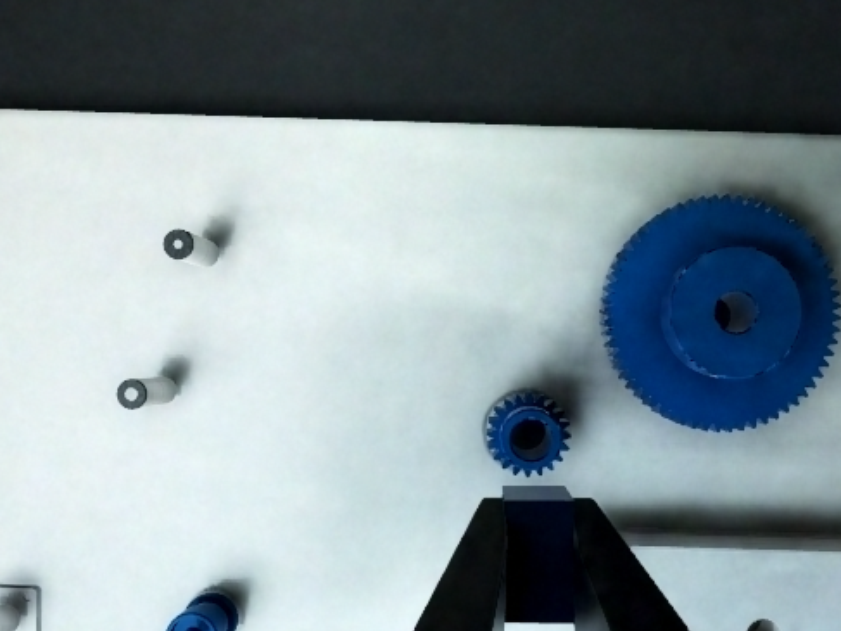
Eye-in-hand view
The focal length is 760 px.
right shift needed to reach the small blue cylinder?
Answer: no
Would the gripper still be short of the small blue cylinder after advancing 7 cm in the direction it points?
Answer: no
